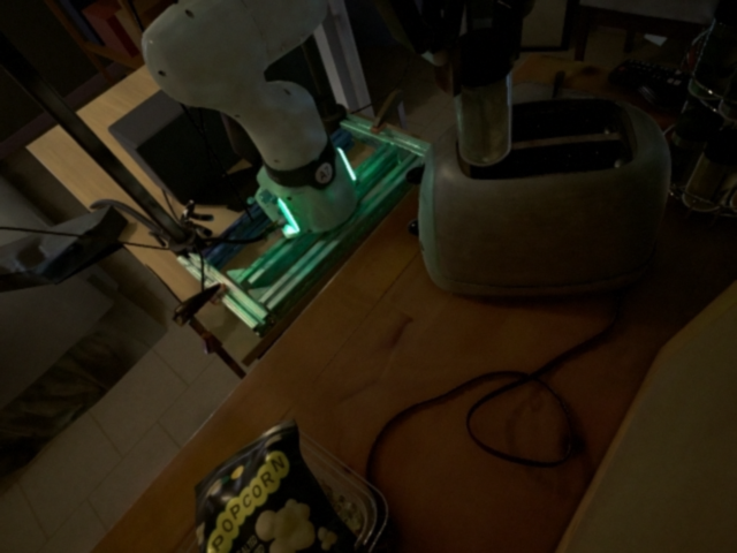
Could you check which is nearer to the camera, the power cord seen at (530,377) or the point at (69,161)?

power cord seen at (530,377)

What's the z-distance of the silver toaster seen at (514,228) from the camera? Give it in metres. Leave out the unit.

0.431

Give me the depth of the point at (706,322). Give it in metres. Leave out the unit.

0.354

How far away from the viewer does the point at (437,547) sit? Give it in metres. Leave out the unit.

0.416

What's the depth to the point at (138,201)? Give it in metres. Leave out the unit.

0.757

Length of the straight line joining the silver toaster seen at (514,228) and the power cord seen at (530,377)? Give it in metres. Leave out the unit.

0.168

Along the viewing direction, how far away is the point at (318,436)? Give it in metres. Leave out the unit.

0.500

